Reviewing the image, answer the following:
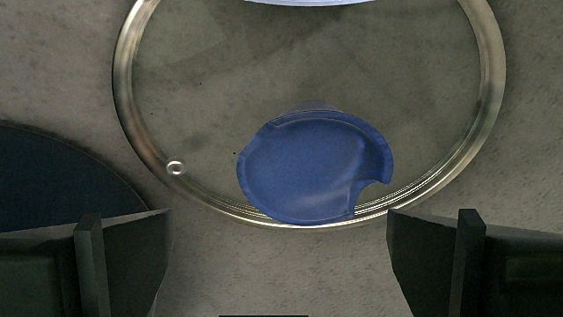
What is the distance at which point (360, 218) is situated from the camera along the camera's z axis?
0.349m

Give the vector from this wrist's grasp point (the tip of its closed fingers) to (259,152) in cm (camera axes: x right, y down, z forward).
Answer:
(-0.8, -2.0, 6.4)

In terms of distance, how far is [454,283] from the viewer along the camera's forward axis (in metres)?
0.140

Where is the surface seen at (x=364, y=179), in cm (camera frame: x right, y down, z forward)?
(3.4, 0.8, 27.6)

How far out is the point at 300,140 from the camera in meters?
0.267

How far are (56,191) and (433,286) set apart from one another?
19.1 cm

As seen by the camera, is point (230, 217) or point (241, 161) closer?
point (241, 161)

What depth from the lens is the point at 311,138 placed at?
0.873 feet

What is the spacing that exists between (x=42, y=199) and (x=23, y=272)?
17.4 centimetres

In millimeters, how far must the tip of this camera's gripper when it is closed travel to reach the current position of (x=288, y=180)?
78

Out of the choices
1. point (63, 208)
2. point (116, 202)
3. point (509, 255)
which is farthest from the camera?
point (116, 202)

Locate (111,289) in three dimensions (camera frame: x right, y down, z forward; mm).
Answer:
(-38, 29, 151)

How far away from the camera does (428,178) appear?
334 mm

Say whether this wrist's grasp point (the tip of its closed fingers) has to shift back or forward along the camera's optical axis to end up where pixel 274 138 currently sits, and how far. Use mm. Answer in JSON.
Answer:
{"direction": "forward", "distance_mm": 62}

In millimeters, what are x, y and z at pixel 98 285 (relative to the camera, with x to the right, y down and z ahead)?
(-37, 25, 135)

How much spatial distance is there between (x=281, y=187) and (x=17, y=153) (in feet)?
0.391

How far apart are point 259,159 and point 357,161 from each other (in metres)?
0.040

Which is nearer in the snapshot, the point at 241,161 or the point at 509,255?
the point at 509,255

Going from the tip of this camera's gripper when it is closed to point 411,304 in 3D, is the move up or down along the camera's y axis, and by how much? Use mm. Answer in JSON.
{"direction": "down", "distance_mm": 21}

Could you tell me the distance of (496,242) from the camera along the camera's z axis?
127mm

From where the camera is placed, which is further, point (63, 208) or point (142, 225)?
point (63, 208)

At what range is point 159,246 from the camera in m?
0.183

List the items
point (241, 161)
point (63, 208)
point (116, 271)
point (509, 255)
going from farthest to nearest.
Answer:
1. point (63, 208)
2. point (241, 161)
3. point (116, 271)
4. point (509, 255)

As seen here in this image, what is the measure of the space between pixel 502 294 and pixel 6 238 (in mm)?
93

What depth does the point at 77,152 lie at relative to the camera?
317mm

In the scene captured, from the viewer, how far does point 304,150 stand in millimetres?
270
